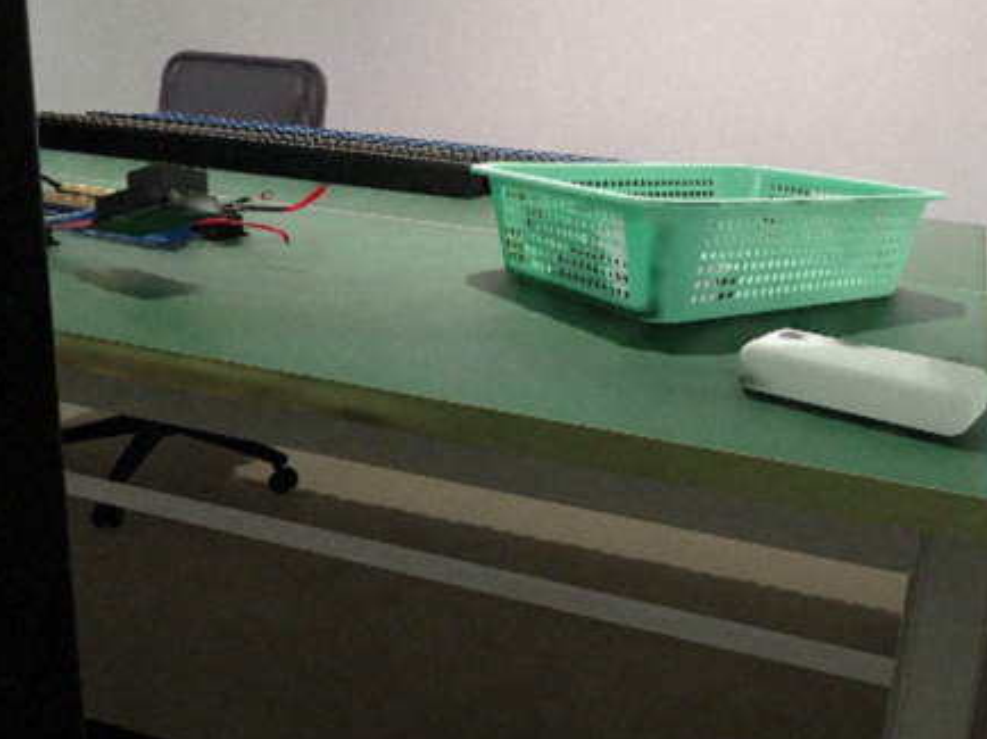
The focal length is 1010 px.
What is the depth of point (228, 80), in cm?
238.0
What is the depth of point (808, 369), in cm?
63.8
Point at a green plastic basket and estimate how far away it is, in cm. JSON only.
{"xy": [665, 260], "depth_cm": 80.0}
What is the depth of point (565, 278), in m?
0.896
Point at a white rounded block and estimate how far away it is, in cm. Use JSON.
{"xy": [881, 380], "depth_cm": 61.6}
